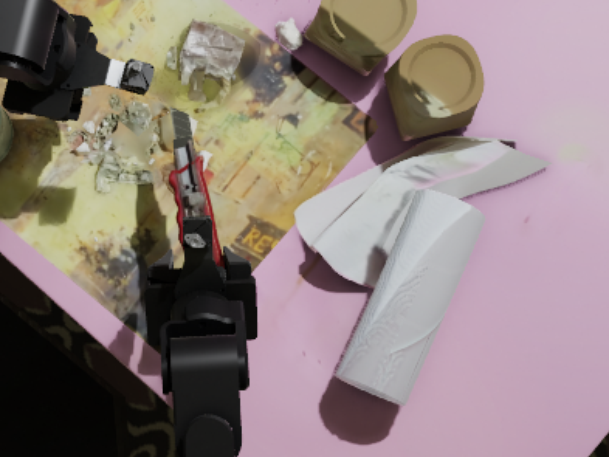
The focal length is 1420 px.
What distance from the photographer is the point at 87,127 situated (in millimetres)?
1488

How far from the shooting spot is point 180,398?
3.959 feet

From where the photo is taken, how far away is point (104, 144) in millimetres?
1488

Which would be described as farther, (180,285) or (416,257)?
(416,257)

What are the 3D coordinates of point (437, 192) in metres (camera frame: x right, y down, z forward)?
(0.133, -0.036, 1.426)

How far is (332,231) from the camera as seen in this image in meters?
1.446

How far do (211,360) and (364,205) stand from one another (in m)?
0.305

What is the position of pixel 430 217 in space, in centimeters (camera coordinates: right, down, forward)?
(12.4, -1.1, 142.2)

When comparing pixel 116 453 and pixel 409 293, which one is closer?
pixel 409 293

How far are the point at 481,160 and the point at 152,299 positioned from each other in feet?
1.263

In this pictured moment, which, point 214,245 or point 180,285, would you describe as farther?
point 214,245

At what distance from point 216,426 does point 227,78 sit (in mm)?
420

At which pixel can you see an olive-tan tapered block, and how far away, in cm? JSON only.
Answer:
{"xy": [451, 70], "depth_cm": 142.8}

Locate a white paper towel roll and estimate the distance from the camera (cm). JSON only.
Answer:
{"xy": [443, 230], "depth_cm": 141.6}

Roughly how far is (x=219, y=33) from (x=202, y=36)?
0.019 m

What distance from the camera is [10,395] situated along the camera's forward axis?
1941 mm

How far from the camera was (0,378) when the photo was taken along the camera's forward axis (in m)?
1.943

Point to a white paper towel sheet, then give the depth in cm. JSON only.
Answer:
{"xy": [371, 211], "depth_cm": 144.7}

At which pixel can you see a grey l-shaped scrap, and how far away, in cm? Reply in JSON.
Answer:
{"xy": [106, 178], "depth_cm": 148.2}

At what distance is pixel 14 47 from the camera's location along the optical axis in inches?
47.85

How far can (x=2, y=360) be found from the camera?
1.947 metres
